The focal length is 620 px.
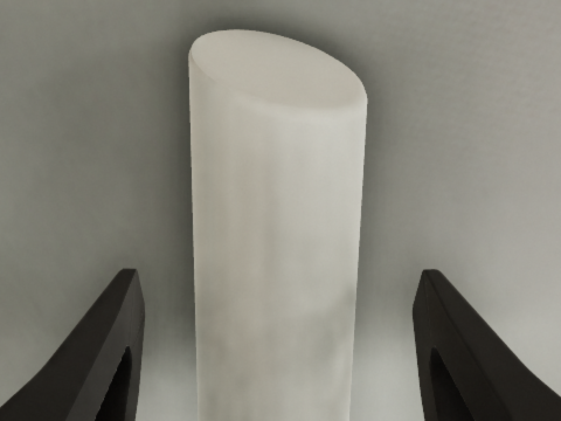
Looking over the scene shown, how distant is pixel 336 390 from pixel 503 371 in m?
0.042

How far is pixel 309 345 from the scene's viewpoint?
0.118m

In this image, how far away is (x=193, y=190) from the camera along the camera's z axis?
12.0 centimetres

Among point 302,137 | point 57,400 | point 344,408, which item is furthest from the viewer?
point 344,408

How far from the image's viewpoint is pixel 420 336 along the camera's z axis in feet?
0.412

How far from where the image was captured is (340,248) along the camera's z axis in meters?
0.116

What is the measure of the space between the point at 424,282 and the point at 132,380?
6.0cm

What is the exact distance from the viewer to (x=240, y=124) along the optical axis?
10.6 cm

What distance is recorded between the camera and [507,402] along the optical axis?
8.6 centimetres

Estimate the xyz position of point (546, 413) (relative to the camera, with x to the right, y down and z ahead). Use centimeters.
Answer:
(3.6, 2.7, 8.4)

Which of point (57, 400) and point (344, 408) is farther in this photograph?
point (344, 408)

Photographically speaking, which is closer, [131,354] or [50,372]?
[50,372]

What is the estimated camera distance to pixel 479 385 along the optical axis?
0.308ft

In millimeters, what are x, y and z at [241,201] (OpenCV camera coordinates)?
(-7, -2, 110)

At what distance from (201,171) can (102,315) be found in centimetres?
3.1

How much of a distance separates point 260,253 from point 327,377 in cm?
3.1

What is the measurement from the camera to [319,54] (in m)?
0.128

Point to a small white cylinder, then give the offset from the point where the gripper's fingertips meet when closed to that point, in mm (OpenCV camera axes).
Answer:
(285, 331), offset (1, 7, -11)
